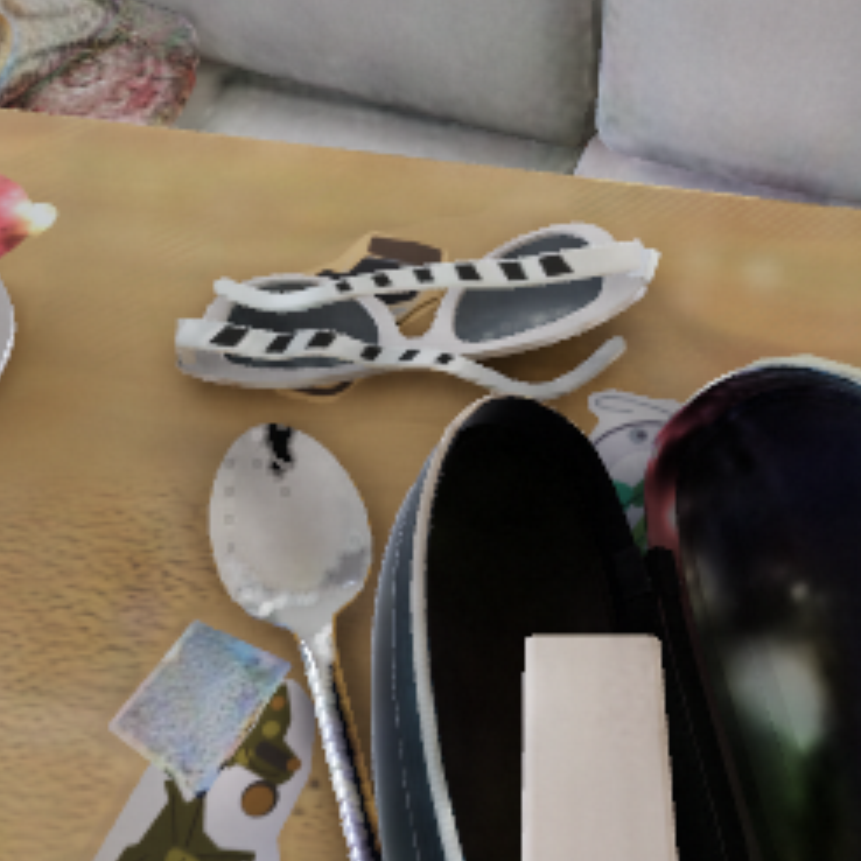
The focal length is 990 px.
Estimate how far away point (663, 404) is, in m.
0.26
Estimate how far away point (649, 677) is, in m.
0.10
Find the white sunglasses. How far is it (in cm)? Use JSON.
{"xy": [502, 306], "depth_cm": 27.2}
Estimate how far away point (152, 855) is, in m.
0.20
